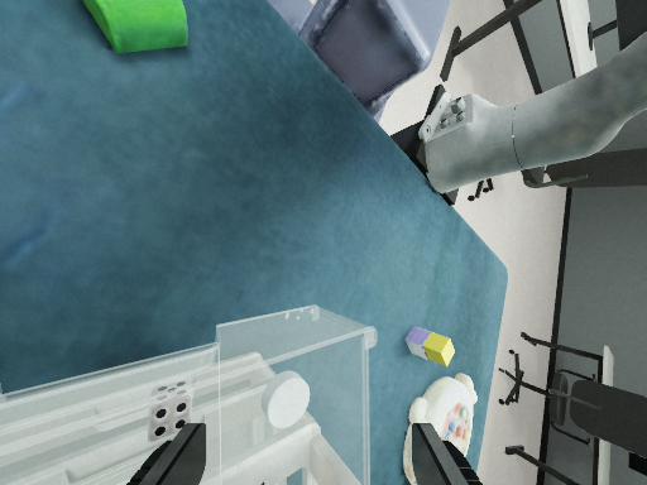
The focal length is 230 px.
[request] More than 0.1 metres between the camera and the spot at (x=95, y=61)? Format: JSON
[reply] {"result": true}
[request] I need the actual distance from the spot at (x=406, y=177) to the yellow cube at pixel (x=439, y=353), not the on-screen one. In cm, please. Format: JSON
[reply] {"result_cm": 32.0}
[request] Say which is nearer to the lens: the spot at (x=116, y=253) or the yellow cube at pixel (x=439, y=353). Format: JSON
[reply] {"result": "spot at (x=116, y=253)"}
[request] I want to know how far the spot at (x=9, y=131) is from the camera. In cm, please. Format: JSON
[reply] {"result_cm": 16.6}
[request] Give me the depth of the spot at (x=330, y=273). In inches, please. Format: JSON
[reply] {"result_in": 13.1}
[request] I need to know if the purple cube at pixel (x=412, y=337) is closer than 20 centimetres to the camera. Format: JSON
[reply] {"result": false}
